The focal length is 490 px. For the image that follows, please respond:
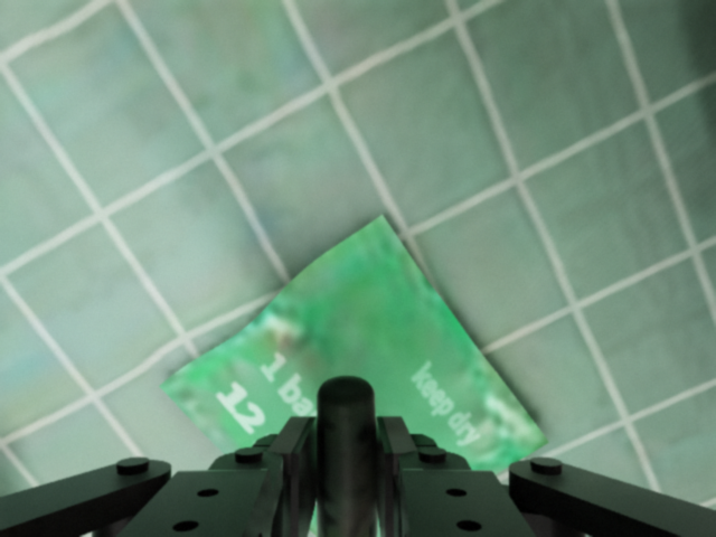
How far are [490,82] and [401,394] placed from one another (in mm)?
96

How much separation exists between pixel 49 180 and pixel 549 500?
150 millimetres

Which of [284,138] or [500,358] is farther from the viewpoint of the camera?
[500,358]

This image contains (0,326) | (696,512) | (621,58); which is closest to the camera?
(696,512)

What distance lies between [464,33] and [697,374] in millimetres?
133

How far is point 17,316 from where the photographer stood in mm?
156

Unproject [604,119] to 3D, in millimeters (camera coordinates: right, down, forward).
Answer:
(70, -43, 141)

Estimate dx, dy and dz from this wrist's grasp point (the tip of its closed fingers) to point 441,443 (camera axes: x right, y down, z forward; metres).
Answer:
(0.030, 0.008, 0.037)

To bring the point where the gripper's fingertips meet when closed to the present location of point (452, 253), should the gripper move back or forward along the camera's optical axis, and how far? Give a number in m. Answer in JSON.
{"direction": "forward", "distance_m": 0.028}

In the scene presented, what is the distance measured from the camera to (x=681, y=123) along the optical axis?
0.141 meters

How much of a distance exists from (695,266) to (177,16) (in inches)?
6.64

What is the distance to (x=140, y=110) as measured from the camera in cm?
13.9

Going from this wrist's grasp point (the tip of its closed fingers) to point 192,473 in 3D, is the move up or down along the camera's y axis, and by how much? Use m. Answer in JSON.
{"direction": "up", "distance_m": 0.022}

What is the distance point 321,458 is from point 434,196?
79 mm

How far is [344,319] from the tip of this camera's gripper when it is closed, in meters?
0.043

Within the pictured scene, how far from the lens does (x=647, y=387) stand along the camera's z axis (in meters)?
0.166

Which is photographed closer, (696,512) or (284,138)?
(696,512)

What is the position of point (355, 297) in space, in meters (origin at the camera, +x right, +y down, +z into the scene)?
(-0.001, 0.009, 0.149)

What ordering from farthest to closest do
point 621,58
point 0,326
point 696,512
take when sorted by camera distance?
1. point 0,326
2. point 621,58
3. point 696,512

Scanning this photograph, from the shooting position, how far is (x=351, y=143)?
0.142 m

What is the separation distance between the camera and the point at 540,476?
0.079m

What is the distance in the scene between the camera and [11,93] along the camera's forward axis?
0.137m

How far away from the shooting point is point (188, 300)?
0.508ft

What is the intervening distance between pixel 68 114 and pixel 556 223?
145mm

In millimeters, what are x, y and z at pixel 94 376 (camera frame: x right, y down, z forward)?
(-86, 35, 162)

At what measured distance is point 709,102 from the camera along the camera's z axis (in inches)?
5.51
